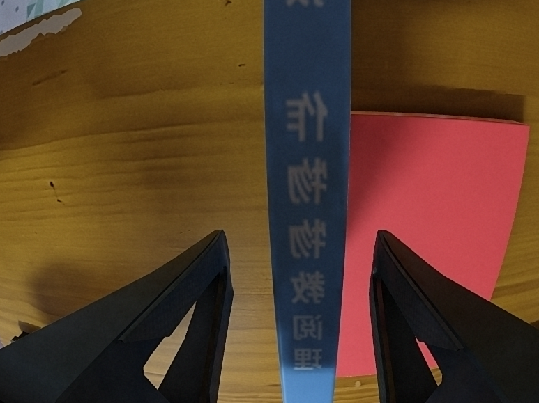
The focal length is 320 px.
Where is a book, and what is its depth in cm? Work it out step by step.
Pixel: (319, 231)
Edges: (267, 183), (348, 183)
Size in the image = 348 - 267 = 81 px
True size: about 1.5 cm
Distance = focal length * true size / size in the image = 320 * 1.5 / 81 = 5.9 cm
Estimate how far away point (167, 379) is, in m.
0.072
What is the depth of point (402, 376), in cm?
7.3
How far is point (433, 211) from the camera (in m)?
0.210
